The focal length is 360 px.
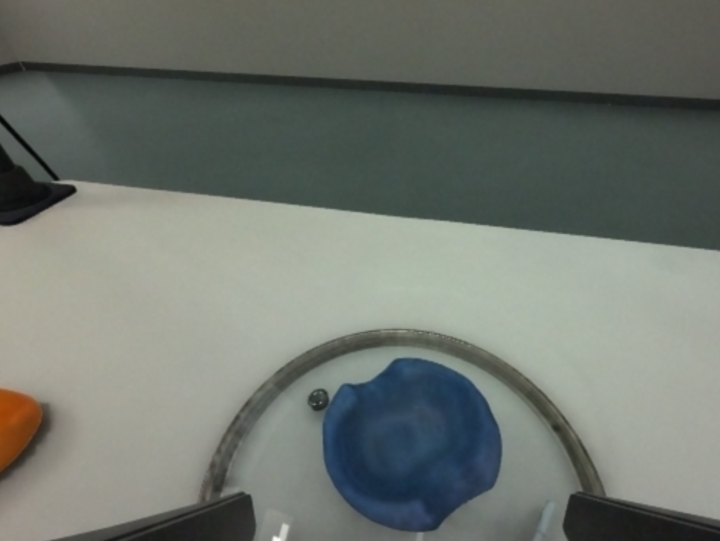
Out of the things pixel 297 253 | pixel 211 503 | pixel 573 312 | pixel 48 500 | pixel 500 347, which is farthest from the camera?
pixel 297 253

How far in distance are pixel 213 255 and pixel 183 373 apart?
116mm

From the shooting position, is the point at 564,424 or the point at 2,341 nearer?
the point at 564,424

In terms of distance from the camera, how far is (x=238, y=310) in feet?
0.804

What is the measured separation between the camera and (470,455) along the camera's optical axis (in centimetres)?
11.1

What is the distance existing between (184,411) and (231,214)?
206 millimetres

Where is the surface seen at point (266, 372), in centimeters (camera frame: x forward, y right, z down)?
(20.4, -5.3, 5.9)

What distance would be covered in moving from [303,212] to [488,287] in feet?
0.609

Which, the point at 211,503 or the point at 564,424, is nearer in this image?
the point at 211,503

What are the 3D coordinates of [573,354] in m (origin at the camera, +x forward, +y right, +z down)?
(0.203, 0.129, 0.051)

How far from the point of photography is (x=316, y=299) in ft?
0.824

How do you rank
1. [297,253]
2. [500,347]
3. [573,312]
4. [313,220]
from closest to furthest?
[500,347]
[573,312]
[297,253]
[313,220]

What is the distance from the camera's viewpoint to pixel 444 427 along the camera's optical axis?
4.98 inches

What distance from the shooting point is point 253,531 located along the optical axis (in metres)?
0.081

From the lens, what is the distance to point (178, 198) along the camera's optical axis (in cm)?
37.7

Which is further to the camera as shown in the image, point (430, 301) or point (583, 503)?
point (430, 301)

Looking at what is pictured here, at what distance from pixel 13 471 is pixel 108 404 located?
0.137ft

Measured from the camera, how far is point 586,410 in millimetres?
175

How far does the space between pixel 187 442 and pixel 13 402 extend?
0.080 meters

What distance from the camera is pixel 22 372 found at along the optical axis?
213 millimetres

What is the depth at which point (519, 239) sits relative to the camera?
0.985 feet

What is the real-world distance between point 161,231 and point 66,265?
0.231 ft

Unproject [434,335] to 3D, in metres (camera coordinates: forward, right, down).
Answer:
(0.209, 0.045, 0.040)
